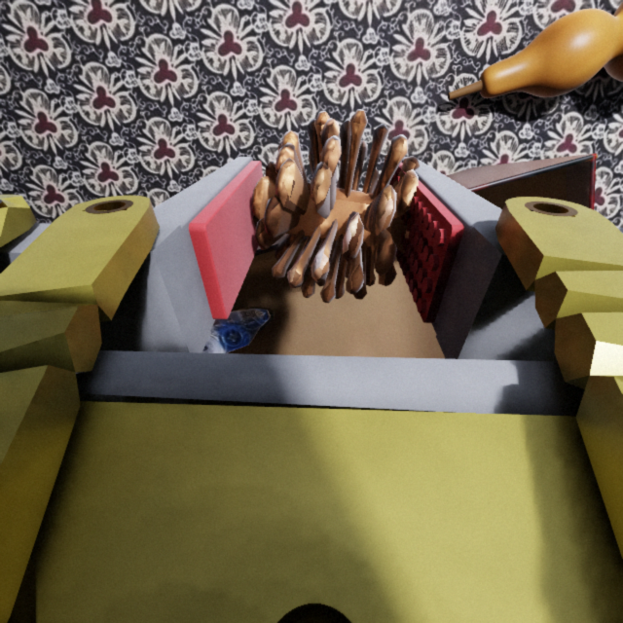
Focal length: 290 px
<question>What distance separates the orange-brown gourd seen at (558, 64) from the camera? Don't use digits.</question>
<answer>One hundred seventy-eight millimetres</answer>
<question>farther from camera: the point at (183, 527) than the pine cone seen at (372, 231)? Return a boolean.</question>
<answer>False</answer>
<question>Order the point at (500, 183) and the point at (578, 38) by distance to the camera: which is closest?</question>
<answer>The point at (500, 183)</answer>
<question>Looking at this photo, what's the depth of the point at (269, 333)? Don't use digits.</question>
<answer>Two hundred seventy-nine millimetres</answer>
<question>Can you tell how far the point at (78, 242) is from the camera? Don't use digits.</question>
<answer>Thirty-two millimetres</answer>
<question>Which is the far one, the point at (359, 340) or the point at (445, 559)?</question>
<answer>The point at (359, 340)</answer>
